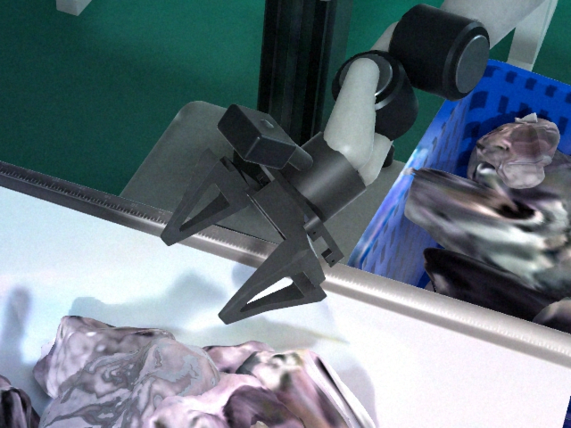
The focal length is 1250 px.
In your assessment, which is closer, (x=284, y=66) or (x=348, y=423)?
(x=348, y=423)

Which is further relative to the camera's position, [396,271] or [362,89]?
[396,271]

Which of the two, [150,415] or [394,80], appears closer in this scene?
[150,415]

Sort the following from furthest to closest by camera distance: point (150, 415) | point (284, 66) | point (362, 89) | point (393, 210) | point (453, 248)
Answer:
point (284, 66) > point (453, 248) > point (393, 210) > point (362, 89) > point (150, 415)

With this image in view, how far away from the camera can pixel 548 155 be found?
1413 mm

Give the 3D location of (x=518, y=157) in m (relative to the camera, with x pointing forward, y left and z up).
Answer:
(1.415, -0.265, 0.064)

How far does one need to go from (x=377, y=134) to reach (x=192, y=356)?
0.784 ft

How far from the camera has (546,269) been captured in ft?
4.729

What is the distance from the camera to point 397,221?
1.345 metres

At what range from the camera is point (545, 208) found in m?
1.460

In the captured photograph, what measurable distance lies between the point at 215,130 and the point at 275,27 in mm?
361

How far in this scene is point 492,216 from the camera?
1.431m

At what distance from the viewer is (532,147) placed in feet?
4.680

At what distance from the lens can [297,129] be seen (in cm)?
184.6

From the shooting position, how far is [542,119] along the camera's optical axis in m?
1.457

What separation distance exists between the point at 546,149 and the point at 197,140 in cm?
75.1

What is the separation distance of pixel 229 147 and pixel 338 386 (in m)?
1.177

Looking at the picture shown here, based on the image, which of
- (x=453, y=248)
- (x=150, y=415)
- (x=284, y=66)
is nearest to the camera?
(x=150, y=415)

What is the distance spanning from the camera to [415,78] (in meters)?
0.959

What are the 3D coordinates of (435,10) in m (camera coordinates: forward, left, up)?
(0.961, -0.116, 0.157)

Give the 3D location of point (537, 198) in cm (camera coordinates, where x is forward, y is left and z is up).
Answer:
(145.5, -29.4, 1.8)

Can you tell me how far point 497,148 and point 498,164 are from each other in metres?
0.018

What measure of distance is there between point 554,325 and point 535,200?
0.240 m
